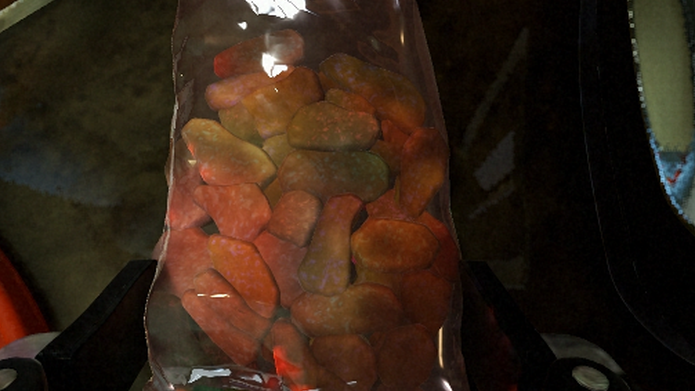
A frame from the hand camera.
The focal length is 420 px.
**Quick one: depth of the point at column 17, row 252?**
13.2 centimetres

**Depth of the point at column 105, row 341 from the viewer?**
8.1 centimetres

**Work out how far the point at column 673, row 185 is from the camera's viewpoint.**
10.8 centimetres

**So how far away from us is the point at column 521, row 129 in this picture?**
15.2 centimetres

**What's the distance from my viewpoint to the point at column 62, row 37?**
15.1 centimetres

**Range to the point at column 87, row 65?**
14.9 centimetres

